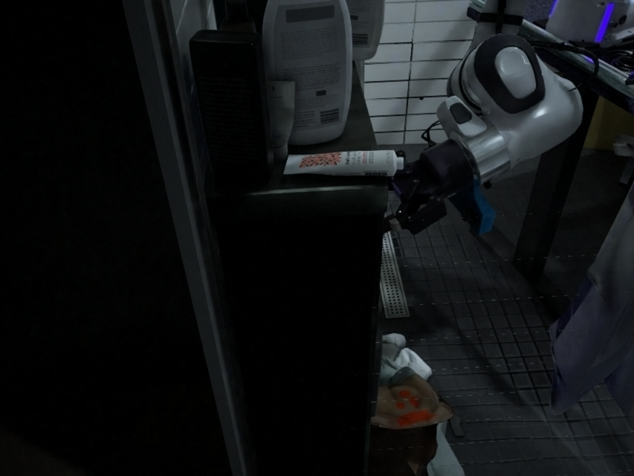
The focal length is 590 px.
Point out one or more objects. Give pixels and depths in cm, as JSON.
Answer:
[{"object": "white tube", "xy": [368, 163], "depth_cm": 66.0}, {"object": "black container", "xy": [244, 112], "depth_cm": 61.1}]

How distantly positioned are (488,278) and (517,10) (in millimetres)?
1098

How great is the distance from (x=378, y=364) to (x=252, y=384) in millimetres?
199

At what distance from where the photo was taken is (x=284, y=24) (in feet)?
2.099

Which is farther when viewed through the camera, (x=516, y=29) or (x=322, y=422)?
(x=322, y=422)

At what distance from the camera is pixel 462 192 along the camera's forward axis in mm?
885

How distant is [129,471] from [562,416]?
1.093 m

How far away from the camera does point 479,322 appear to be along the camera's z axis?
1.725 metres

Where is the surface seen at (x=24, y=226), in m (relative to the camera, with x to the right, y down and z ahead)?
(-0.619, -0.024, 1.250)

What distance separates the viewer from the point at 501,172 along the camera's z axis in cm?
82.6

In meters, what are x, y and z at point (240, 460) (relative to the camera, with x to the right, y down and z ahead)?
(-0.127, 0.370, 0.982)

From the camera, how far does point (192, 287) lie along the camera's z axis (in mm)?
710

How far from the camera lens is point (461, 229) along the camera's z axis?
2.039 metres

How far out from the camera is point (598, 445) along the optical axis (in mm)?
1432

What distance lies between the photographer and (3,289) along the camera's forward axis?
1366 millimetres

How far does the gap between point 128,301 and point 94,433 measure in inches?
15.63

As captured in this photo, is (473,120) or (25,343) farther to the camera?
(25,343)

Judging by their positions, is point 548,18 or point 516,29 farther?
point 548,18
